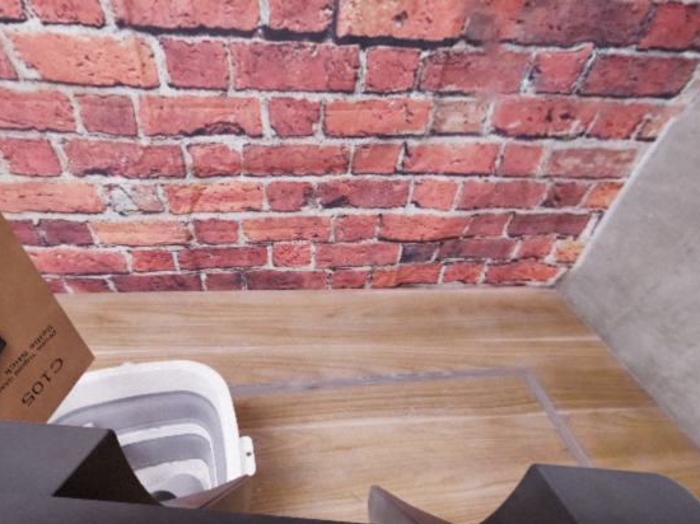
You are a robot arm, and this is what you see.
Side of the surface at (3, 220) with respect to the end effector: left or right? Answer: left
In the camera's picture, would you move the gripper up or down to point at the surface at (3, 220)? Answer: up
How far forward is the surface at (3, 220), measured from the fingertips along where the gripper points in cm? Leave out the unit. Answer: 11.7
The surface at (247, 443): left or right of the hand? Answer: left
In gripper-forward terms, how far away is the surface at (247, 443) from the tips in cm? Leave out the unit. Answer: 16.3
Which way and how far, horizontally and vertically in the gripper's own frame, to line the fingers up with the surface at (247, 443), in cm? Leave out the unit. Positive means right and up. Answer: (-7.3, -14.2)
